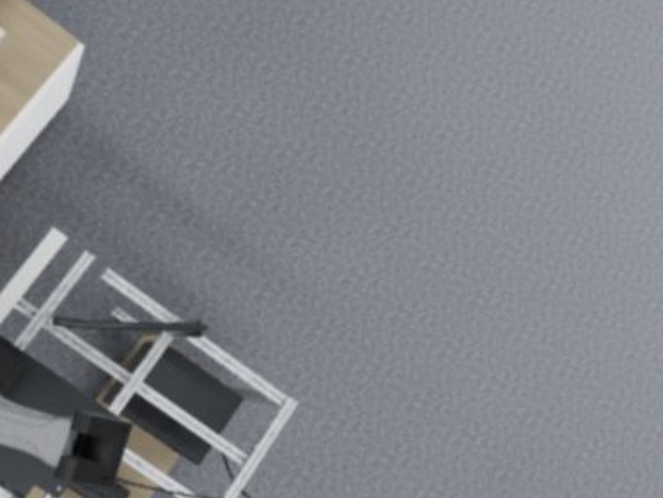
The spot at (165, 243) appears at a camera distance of 2.41 m.
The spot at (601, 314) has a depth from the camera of 2.77 m.
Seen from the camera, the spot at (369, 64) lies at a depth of 2.62 m.
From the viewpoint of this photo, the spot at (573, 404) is 2.72 m away.
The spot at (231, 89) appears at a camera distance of 2.49 m.
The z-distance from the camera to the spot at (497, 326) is 2.67 m.
